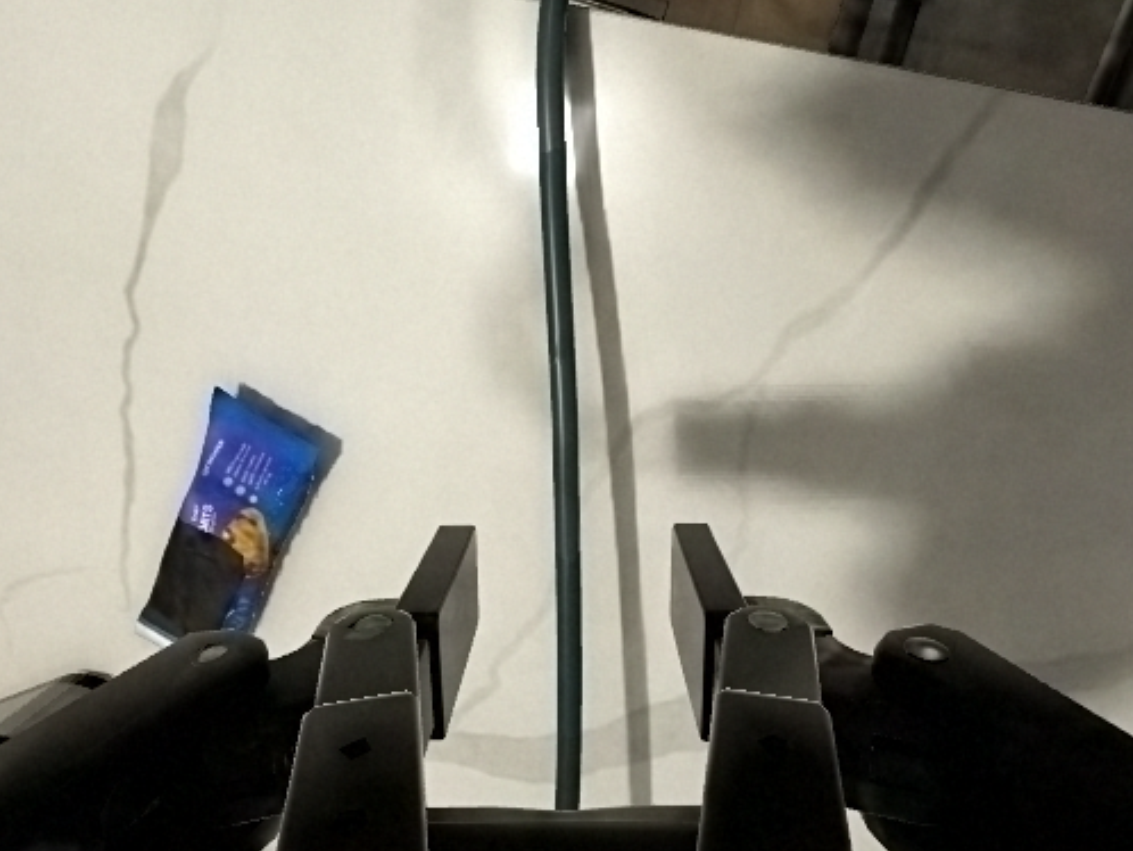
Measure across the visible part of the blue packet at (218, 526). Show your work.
Real size ≈ 4.6 cm
Endpoints: (177, 513), (282, 548)
Apparent size = √((282 - 177)² + (548 - 513)²) = 111 px
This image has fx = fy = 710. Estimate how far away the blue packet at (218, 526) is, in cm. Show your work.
Depth = focal length · real size / apparent size = 710 · 4.6 / 111 = 29.4 cm
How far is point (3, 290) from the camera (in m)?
0.291
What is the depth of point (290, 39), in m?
0.232
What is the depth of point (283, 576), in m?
0.304
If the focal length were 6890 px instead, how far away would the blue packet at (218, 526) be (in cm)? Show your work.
Depth = focal length · real size / apparent size = 6890 · 4.6 / 111 = 285.5 cm
